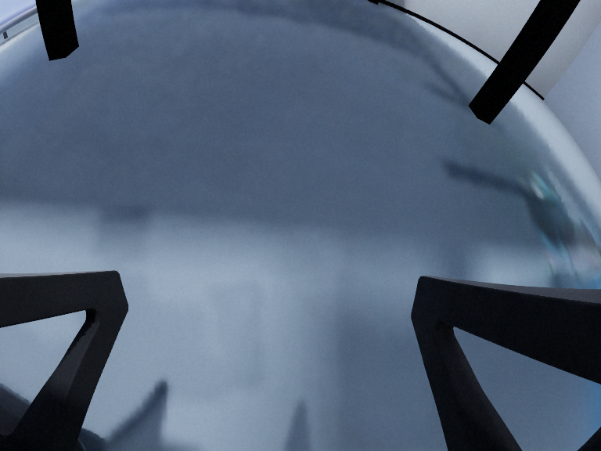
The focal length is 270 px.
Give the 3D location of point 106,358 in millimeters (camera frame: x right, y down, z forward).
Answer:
(-56, 39, 56)

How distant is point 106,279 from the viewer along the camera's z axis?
6.2 cm

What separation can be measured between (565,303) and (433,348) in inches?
1.57

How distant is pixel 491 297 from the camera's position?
0.122ft

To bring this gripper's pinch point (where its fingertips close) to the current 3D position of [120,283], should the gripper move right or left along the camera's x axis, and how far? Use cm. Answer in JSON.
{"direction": "left", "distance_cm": 4.5}

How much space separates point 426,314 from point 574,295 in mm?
42

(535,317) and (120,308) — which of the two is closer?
(535,317)

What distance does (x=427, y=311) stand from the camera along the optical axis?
0.200 ft

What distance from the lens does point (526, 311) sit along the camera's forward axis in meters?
0.028

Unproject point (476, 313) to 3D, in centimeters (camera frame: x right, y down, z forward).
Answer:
(3.3, 1.7, 4.1)

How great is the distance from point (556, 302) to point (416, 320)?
4.7 cm

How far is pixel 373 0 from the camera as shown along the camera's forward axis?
1028 mm

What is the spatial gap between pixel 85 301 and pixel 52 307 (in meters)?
0.012

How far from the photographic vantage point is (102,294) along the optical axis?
2.33 inches

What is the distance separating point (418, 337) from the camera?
6.5 centimetres

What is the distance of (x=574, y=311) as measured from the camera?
0.063 feet

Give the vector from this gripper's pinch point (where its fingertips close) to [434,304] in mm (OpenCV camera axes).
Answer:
(44, -1, -13)

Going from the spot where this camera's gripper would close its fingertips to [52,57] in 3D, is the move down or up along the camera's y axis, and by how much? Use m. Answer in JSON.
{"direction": "up", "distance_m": 0.351}

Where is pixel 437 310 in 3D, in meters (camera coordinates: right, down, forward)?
(0.033, 0.020, 0.056)

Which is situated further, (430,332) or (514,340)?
(430,332)

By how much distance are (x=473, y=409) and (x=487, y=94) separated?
658 millimetres

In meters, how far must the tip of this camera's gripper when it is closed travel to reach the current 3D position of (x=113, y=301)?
0.045

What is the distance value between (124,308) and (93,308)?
0.049 feet

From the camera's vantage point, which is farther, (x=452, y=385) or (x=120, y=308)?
(x=120, y=308)

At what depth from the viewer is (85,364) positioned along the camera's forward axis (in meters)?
0.047
